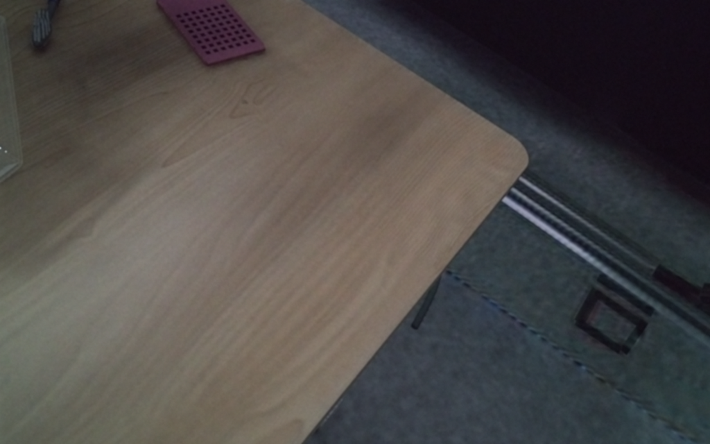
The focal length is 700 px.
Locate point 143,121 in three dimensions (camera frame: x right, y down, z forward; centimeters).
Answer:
(-15.4, -7.3, 51.2)

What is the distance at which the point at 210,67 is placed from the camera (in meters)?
0.56

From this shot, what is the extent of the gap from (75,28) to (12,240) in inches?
8.14

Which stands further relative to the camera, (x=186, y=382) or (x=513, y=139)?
(x=513, y=139)

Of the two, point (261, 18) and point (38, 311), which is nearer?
point (38, 311)

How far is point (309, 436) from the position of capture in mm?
407

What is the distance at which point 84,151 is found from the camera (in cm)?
48.3

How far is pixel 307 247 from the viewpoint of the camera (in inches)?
18.76

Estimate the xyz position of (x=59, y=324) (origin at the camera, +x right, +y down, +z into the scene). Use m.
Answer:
(-0.170, 0.059, 0.404)

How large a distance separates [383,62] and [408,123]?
7.5 centimetres

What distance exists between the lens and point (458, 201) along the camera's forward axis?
53.5 cm

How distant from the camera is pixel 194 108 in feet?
1.74

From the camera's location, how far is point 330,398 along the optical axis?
0.41 meters

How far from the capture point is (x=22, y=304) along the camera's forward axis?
1.331 feet

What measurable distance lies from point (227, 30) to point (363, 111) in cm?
13.4

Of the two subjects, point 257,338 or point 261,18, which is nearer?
point 257,338

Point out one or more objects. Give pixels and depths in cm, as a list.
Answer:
- pink perforated panel (218, 34): 58.2 cm

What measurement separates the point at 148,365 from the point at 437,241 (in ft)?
0.71
